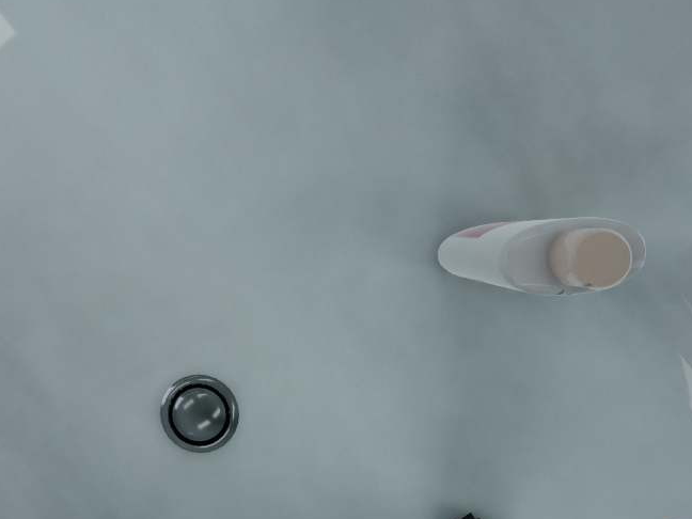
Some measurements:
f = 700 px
Give me the range from the camera to the silver tub drain at [190, 411]. No need to be exact.
22 inches
Is the spot at pixel [198, 434] out past 9.4 inches from the camera? Answer yes or no.
yes
Depth-wise, the bottle at [524, 254] or the spot at pixel [223, 440]: which comes first?
the bottle at [524, 254]
Tell me if the spot at pixel [560, 270] is beyond 7.6 inches from the camera. Answer yes or no.
yes
Between the silver tub drain at [190, 411] and the bottle at [524, 254], what's the distance? No need to be exact.
12 inches
Compared with the spot at pixel [237, 415], is the spot at pixel [602, 260] closer to the camera? Answer yes or no.
yes
